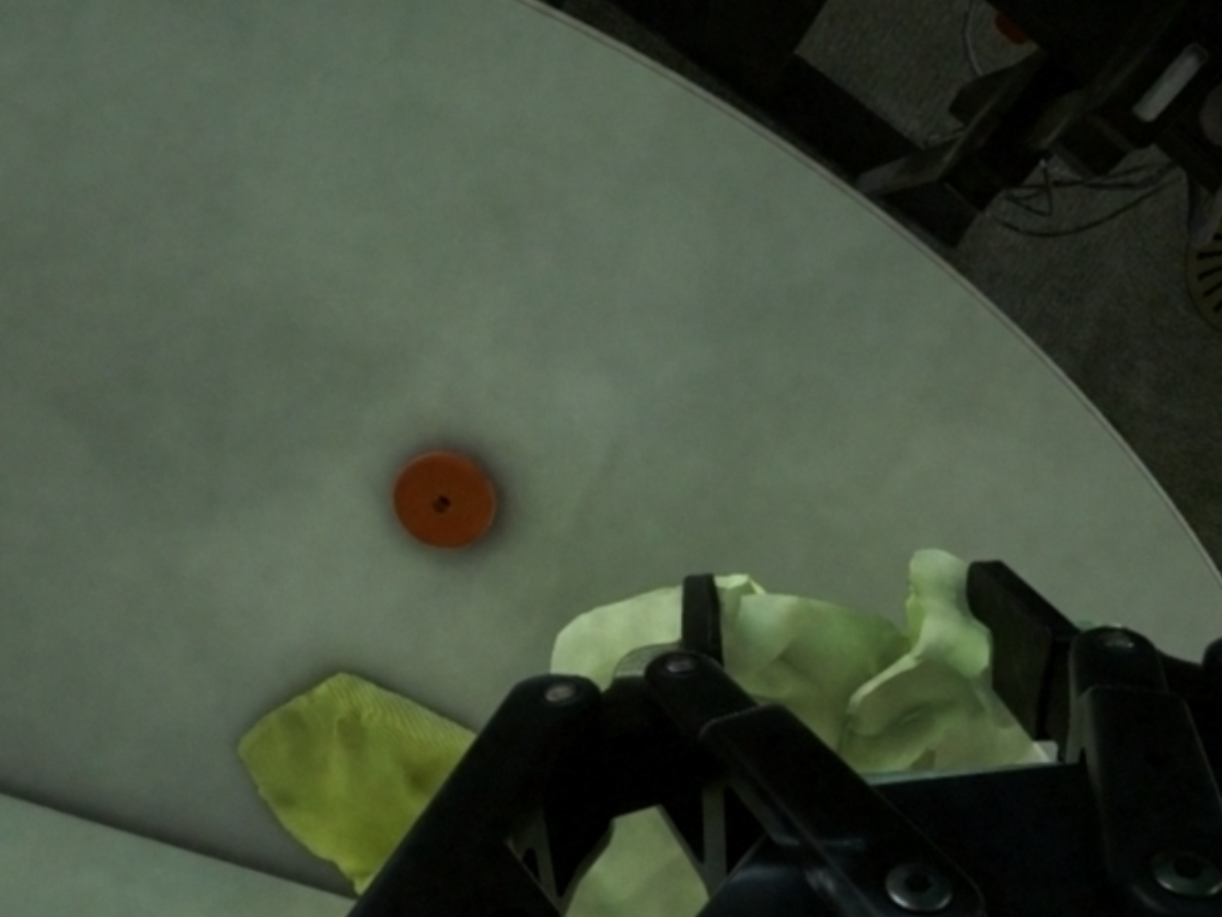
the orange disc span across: 37 mm
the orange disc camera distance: 296 mm
